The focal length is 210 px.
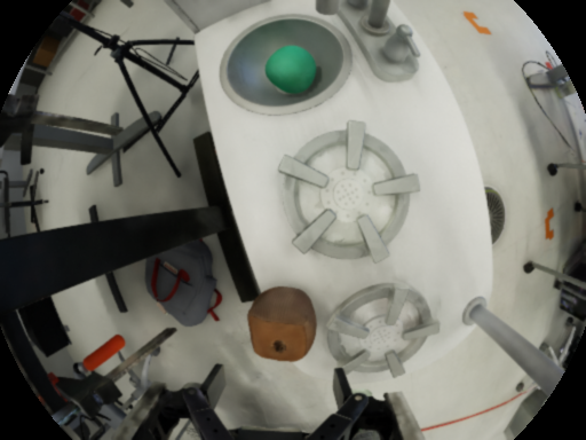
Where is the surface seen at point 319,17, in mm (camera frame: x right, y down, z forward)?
(36, -267, 193)

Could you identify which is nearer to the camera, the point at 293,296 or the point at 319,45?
the point at 293,296

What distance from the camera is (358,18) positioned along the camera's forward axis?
0.17m

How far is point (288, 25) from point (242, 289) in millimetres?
718

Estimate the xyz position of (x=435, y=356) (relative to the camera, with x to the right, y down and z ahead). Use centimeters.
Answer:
(20.5, 19.7, 21.6)

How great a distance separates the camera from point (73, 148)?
523 millimetres

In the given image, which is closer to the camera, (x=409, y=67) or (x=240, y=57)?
(x=409, y=67)

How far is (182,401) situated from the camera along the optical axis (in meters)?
0.08

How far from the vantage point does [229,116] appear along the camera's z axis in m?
0.23

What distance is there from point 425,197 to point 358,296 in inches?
5.09

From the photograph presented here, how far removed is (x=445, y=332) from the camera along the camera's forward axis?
212mm

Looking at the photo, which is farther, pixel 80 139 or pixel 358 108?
pixel 80 139

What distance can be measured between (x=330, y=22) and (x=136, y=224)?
1.416 ft

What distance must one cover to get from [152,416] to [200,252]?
674 mm

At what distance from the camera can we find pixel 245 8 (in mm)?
202

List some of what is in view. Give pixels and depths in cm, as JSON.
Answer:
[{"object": "brown plush toy", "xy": [287, 330], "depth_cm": 17.7}, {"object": "grey tap spout", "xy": [377, 13], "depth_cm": 14.1}, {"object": "tap handle", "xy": [402, 39], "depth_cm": 13.8}, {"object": "backpack", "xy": [174, 268], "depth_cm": 69.7}]

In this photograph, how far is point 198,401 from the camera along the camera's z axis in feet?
0.27

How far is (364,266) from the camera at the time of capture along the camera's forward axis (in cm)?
22.0
